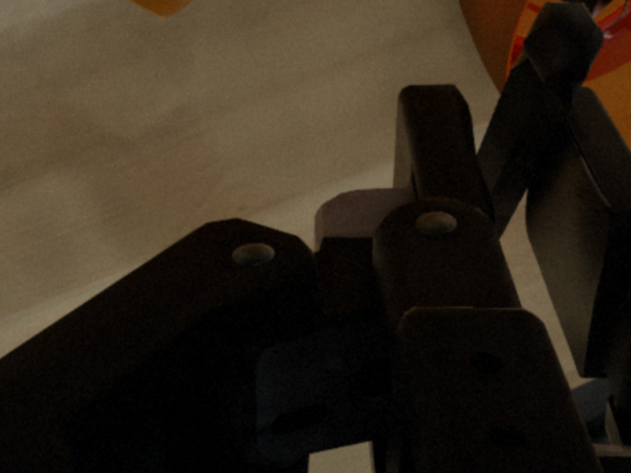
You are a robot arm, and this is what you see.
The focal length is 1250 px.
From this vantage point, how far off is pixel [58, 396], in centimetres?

About 9.6 cm.

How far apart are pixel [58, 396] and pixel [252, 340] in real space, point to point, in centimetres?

Best guess: 2.2 cm.

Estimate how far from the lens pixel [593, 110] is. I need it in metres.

Depth: 0.156 m.

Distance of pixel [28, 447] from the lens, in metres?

Roughly 0.091 m.

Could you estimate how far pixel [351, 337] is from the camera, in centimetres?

I'd say 11.9 cm.

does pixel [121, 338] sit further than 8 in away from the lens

no

